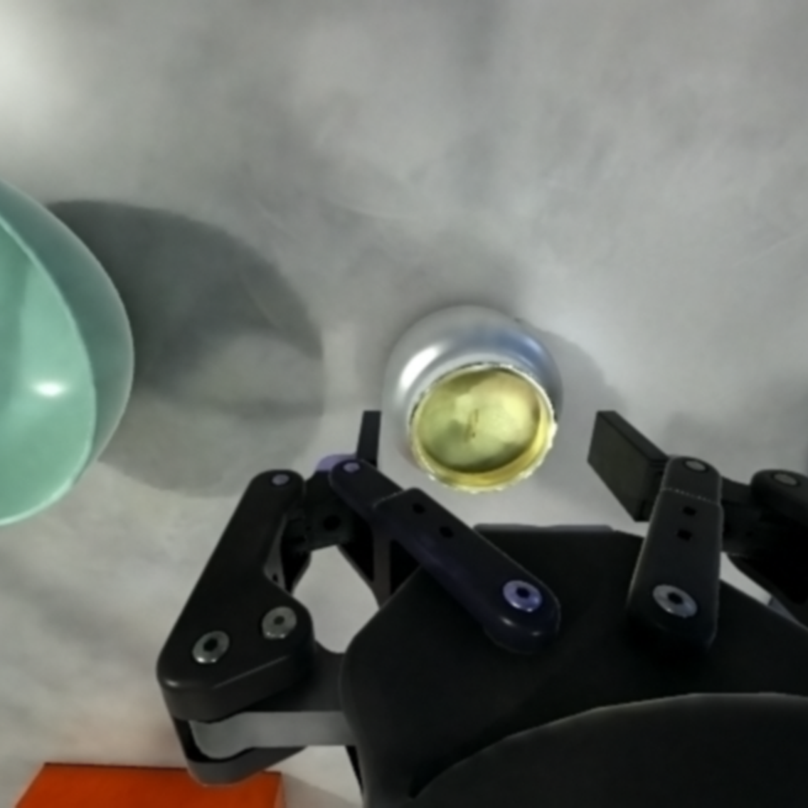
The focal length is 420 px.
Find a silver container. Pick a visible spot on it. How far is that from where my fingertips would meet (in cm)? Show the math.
Where the fingertips would meet: at (483, 423), depth ≈ 16.9 cm
Silver container: at (470, 391), depth ≈ 17.7 cm
Ahead = object depth - fingertip depth = 17.7 - 16.9 = 0.8 cm
Right of the fingertips ≈ -0.3 cm
Down from the fingertips ≈ -1.3 cm
Straight-line distance = √(ahead² + right² + down²) = √(0.8² + (-0.3)² + (-1.3)²) = 1.6 cm
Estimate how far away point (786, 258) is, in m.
0.198
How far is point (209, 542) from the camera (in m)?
0.272
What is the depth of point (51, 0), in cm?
16.7
